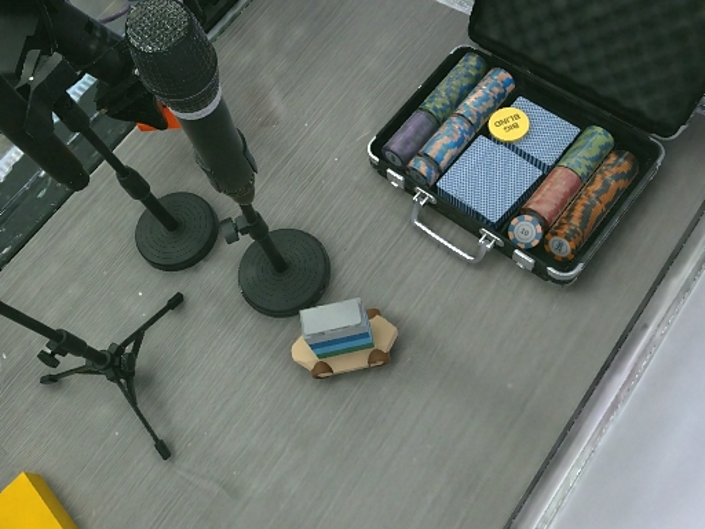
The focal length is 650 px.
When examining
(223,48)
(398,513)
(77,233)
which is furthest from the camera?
(223,48)

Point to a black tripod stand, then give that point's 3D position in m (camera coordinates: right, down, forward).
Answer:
[114, 368], at (-0.264, 0.115, 0.718)

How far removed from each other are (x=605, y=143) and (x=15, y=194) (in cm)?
78.7

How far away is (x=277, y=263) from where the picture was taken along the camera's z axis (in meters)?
0.755

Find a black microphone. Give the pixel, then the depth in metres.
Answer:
[189, 66], 0.355 metres

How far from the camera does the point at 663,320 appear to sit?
73.8 cm

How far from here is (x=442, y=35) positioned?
0.913 m

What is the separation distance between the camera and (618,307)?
0.722 meters

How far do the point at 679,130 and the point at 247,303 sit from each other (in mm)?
542

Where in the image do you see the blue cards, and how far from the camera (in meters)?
(497, 172), 0.781 meters

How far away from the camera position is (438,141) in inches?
31.24

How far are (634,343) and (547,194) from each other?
19.3 cm

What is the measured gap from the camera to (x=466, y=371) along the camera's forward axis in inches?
28.35

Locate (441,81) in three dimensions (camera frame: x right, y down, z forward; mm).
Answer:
(117, -241, 855)

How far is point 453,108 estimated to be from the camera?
2.711 ft

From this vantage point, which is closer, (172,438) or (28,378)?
(172,438)

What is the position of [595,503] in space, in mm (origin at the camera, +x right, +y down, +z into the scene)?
(184, 181, 491)

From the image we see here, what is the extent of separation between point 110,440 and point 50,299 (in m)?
0.212

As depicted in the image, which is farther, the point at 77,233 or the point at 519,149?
the point at 77,233

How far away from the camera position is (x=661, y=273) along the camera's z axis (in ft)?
2.490
